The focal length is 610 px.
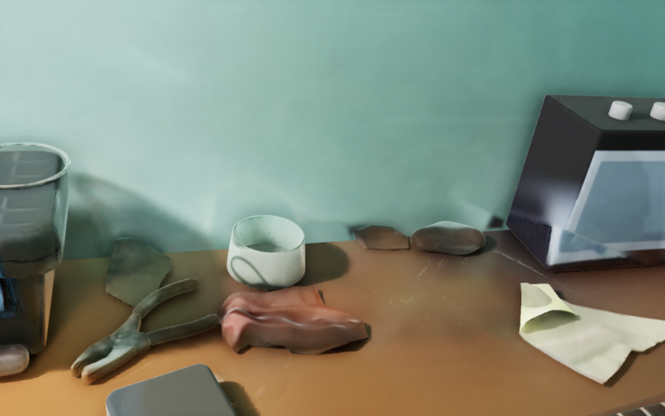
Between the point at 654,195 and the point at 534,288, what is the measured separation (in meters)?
0.134

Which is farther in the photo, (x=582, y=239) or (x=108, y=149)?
(x=582, y=239)

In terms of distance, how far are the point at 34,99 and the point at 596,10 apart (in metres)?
0.444

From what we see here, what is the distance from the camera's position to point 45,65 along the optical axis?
40.2 centimetres

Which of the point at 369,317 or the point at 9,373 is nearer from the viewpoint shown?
the point at 9,373

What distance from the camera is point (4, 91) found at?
0.402 metres

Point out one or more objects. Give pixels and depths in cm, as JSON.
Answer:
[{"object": "small white cup", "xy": [274, 247], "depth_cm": 51.5}, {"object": "pliers", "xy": [112, 357], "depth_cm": 37.9}, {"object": "reddish-brown cloth", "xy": [267, 320], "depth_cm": 42.4}, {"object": "beige cloth", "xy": [589, 348], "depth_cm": 45.3}, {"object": "flat grey-green scrap", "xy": [128, 264], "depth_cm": 47.0}]

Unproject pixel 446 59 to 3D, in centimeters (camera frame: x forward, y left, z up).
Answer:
(49.4, -9.2, 12.0)

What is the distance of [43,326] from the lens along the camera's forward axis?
377 mm

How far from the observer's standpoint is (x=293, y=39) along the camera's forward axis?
446 millimetres

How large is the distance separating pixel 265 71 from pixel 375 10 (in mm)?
93

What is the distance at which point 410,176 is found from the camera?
1.785 feet

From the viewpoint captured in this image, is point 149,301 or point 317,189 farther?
point 317,189

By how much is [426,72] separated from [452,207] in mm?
142

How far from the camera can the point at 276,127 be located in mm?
478

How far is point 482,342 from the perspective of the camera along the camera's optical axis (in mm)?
447

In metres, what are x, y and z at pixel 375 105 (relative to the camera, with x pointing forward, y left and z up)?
(0.496, -0.035, 0.083)

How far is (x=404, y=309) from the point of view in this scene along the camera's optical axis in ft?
1.540
